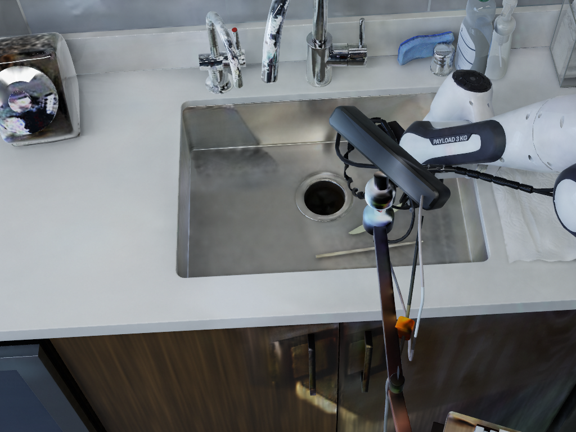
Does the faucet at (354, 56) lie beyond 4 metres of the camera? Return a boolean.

false

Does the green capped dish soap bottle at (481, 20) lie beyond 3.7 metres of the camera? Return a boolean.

false

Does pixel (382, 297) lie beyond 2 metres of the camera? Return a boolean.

false

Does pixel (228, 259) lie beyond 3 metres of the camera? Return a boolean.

false

